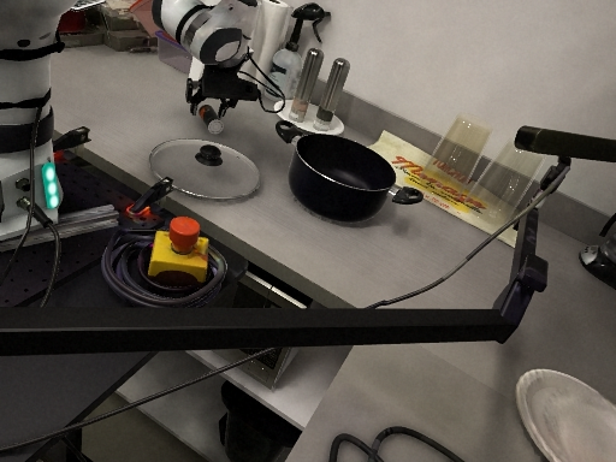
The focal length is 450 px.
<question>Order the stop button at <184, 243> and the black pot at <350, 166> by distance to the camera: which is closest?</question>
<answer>the stop button</answer>
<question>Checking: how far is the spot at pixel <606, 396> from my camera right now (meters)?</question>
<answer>0.821 m</answer>
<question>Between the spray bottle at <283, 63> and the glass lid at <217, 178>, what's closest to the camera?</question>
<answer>the glass lid</answer>
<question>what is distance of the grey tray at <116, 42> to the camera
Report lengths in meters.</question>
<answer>1.401 m</answer>
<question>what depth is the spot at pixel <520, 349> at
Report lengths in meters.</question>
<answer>0.853 m</answer>
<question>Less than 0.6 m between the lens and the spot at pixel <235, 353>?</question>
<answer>nope</answer>
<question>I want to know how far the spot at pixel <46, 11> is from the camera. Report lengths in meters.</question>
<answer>0.448 m</answer>
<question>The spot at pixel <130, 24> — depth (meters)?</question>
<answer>1.474 m</answer>
